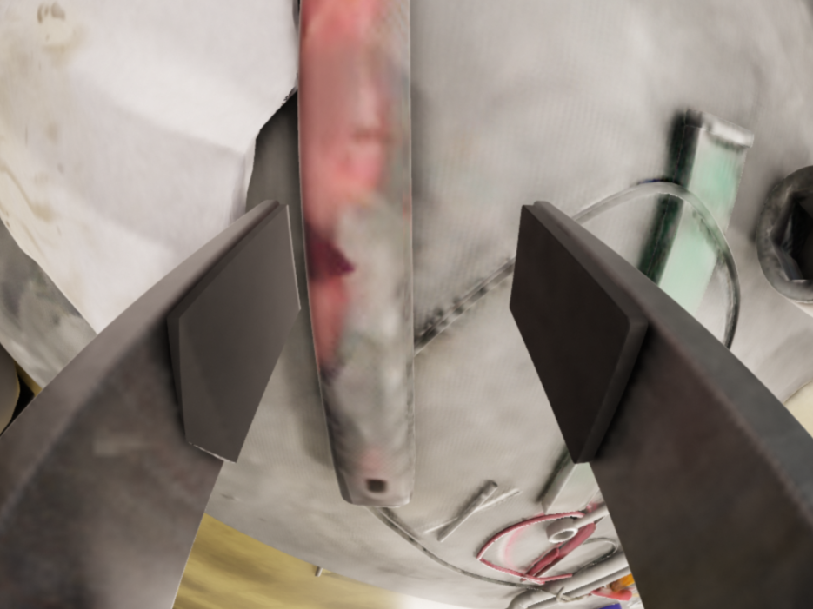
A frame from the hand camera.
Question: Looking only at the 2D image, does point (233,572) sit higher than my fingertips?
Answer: no

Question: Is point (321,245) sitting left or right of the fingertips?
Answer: left

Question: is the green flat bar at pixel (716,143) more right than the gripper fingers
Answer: yes

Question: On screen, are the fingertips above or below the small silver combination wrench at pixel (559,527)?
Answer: above

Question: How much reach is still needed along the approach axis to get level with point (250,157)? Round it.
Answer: roughly 2 cm

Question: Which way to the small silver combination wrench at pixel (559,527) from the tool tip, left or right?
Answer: right

